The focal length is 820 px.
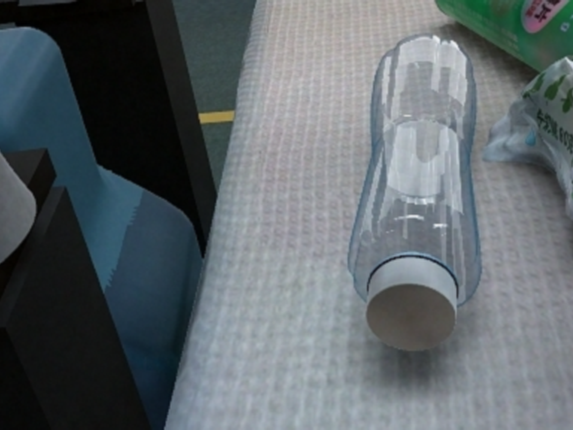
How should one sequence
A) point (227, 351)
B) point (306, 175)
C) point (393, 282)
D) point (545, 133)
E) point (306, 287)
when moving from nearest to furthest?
point (393, 282) → point (227, 351) → point (306, 287) → point (545, 133) → point (306, 175)

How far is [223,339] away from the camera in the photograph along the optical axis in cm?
39.5

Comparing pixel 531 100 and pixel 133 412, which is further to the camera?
pixel 133 412

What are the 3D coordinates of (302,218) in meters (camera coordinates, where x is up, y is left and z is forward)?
(-0.002, -0.009, 0.470)

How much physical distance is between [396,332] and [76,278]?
0.274m

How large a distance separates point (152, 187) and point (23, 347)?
0.533 meters

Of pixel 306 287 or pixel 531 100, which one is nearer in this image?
pixel 306 287

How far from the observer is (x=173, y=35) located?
3.205ft

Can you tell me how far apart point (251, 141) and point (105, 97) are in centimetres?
40.6

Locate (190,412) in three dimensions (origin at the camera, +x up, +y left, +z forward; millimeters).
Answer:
(-86, 42, 359)

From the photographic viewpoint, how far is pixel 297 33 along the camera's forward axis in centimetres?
70.4

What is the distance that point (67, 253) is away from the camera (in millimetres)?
539

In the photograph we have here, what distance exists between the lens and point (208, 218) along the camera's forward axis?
105.7 cm

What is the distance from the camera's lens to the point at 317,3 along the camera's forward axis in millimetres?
759

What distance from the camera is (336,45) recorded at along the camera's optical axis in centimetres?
67.3

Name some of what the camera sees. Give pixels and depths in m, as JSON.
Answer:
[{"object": "clear water bottle", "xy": [415, 199], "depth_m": 0.361}]

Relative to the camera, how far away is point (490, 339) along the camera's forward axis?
1.209ft

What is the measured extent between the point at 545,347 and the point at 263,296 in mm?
140
